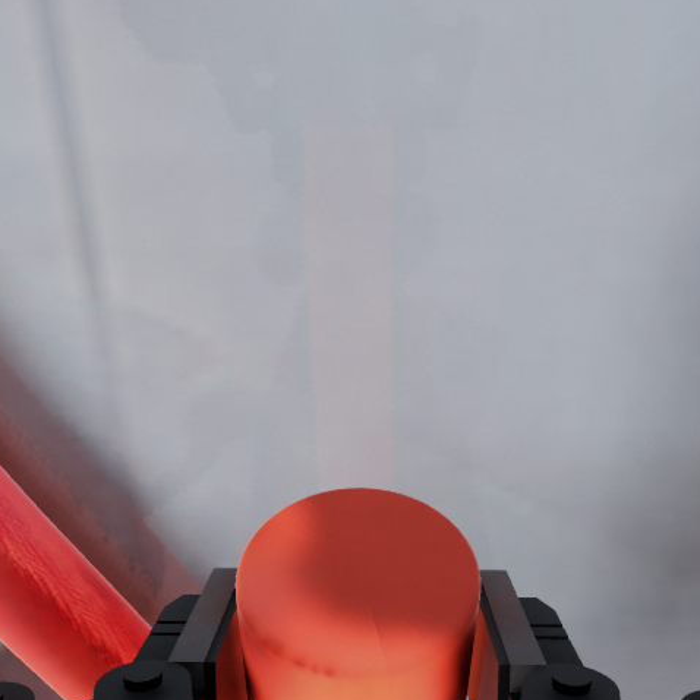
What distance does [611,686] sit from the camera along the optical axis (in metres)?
0.107

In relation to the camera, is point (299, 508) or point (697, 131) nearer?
point (299, 508)

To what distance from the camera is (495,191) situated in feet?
0.770

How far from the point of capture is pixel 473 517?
0.970ft

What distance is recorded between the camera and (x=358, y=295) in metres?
0.251

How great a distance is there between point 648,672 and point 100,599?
217 mm

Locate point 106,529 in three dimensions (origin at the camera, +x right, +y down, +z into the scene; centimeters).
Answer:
(-8.5, 6.3, 29.7)

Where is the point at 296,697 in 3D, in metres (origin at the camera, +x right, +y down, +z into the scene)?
(-0.008, 0.051, 0.122)

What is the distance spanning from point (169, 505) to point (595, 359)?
151mm

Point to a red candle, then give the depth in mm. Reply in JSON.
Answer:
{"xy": [352, 612], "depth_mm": 124}

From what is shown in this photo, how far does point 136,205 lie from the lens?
0.775 feet

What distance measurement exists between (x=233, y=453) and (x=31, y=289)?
8.2 cm

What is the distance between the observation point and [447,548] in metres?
0.134

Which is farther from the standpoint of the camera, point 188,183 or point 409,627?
point 188,183

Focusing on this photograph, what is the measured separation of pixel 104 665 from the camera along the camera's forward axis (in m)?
0.282

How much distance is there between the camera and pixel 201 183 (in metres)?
0.233

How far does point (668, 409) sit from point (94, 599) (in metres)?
0.199

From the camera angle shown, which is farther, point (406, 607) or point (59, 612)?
point (59, 612)
